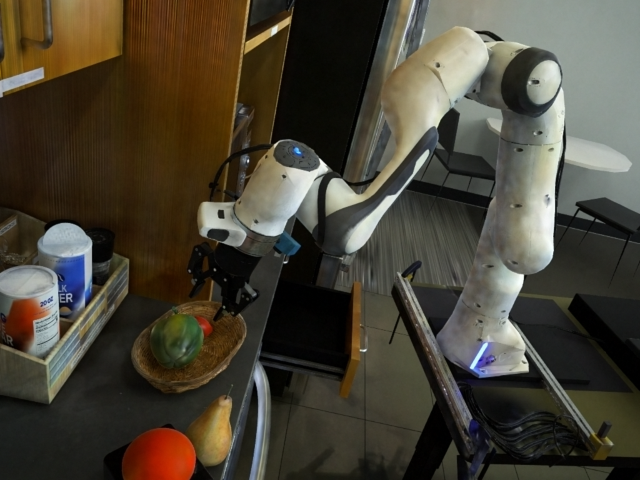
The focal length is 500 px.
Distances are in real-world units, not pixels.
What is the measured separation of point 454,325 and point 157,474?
29.62 inches

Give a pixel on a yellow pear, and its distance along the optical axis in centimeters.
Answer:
[216,440], 69.7 centimeters

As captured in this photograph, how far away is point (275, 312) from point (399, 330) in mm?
1397

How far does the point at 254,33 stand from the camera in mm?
893

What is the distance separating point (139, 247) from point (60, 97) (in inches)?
11.61

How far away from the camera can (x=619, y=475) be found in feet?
5.21

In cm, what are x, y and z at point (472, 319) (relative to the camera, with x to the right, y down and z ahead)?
(33.5, 17.5, 110.3)

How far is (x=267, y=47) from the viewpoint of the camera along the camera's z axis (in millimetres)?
1333

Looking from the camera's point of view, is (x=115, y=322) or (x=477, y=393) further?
(x=477, y=393)

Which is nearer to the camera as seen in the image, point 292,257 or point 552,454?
point 552,454

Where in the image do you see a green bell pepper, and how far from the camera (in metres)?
(174, 343), 0.813 metres

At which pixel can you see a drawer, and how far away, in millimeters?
(308, 314), 1286 millimeters

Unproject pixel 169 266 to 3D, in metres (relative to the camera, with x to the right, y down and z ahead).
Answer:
(-0.294, 0.052, 0.982)

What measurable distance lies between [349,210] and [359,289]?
55.8cm

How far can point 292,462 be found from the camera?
5.749 ft

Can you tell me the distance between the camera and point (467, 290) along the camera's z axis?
1112 mm

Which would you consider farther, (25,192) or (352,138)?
(352,138)

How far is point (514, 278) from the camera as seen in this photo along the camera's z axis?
3.498ft

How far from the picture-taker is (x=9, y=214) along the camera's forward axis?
937 mm

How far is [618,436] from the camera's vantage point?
3.514 feet
